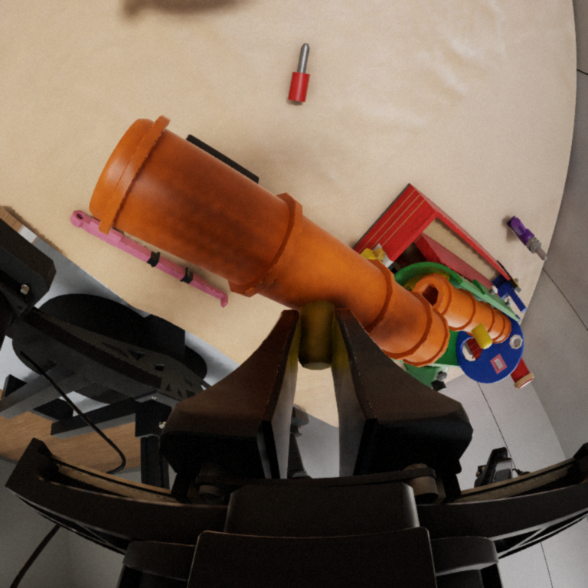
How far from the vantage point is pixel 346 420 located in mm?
78

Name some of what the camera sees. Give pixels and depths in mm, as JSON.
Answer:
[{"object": "orange ringed tube", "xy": [325, 272], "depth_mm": 111}, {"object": "pink rod", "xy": [175, 272], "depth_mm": 280}, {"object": "pin", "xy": [299, 88], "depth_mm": 178}]

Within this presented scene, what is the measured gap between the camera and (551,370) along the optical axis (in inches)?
21.67

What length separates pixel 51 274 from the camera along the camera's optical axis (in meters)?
0.216

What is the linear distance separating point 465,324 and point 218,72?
0.297m

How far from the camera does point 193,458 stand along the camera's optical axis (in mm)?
54

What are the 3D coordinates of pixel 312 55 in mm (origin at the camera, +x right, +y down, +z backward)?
(13, -169, -171)

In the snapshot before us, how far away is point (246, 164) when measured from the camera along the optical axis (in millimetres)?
229

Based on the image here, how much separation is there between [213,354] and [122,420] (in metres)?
0.260

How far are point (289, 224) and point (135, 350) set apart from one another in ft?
1.224

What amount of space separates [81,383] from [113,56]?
471mm

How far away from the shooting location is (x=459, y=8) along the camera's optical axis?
0.141 metres

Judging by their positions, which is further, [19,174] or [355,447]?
[19,174]

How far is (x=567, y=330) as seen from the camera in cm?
44.3

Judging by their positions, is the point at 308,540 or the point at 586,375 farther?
the point at 586,375

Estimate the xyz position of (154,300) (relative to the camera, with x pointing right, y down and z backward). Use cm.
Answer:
(-15.7, 0.7, -31.9)

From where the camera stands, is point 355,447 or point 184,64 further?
point 184,64

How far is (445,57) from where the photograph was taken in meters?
0.178
